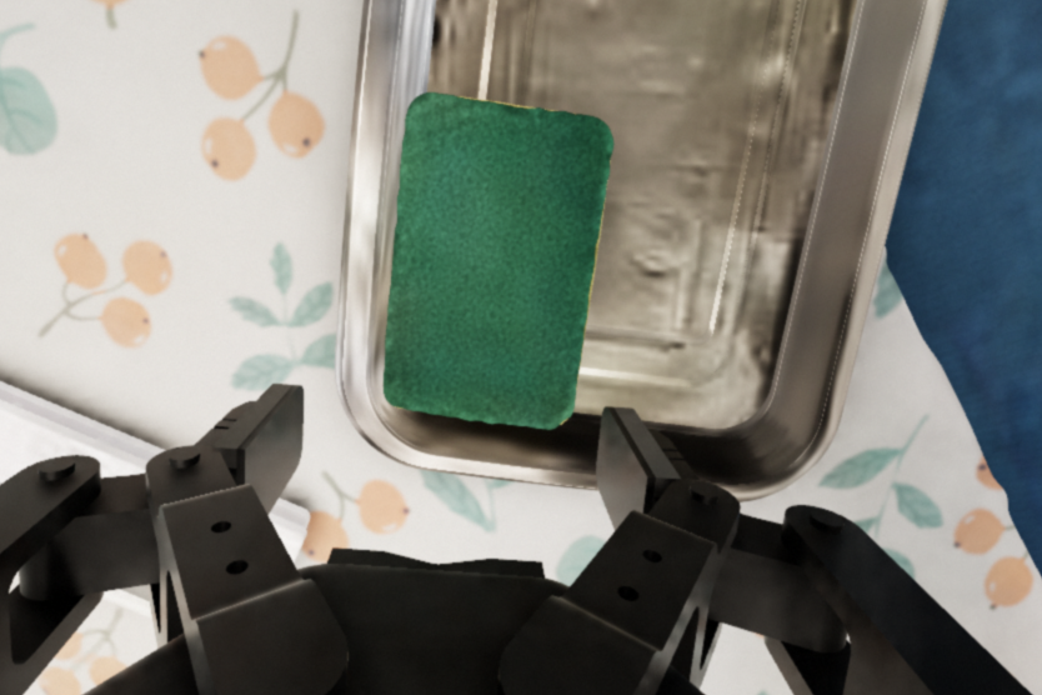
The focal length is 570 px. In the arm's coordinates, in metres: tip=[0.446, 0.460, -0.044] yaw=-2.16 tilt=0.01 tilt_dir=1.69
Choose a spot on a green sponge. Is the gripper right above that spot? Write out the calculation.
Green sponge: at (486, 213)
Spot straight below the gripper: (458, 368)
Offset right in the picture ≈ 0.005 m
Offset up in the picture ≈ 0.053 m
Picture right, in the arm's axes = (cos(yaw), sin(yaw)) = (cos(-2.16), sin(-2.16)) = (-0.556, -0.831)
Picture up, in the arm's axes = (-sin(yaw), cos(yaw)) = (0.831, -0.556)
Move = offset right × picture right + offset up × picture up = 0.005 × (-0.556, -0.831) + 0.053 × (0.831, -0.556) = (0.041, -0.034) m
New position = tip + move = (0.446, 0.460) + (0.041, -0.034) = (0.487, 0.426) m
Distance to move = √(0.041² + (-0.034)²) = 0.053 m
Lined up (within 0.02 m)? 0.053 ≥ 0.02, so no
